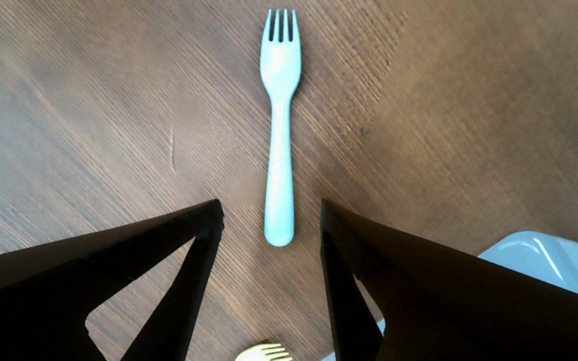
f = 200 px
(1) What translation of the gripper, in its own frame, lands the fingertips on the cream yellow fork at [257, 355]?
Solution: 1.8 centimeters to the left, 15.1 centimeters down, 1.0 centimeters forward
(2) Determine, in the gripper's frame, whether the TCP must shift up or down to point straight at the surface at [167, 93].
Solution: up
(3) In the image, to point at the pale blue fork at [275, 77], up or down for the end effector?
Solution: up
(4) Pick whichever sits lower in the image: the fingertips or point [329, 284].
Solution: point [329, 284]
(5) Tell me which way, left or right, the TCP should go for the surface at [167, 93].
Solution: left
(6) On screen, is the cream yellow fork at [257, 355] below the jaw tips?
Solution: yes
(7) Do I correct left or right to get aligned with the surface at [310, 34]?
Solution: right
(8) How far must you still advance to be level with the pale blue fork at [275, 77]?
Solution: approx. 6.3 centimeters
